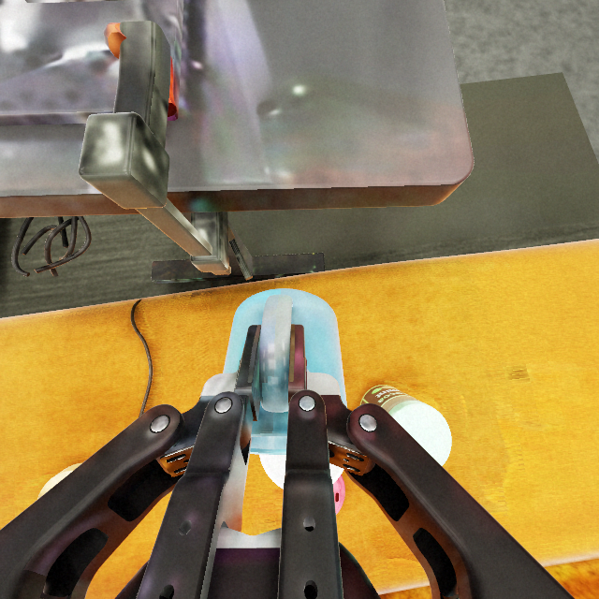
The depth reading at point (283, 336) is 0.106 m.
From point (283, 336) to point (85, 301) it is 1.091 m.
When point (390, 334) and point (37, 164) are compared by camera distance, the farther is point (390, 334).
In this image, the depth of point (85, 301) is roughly 0.878 m.
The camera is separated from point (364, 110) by 0.149 m.
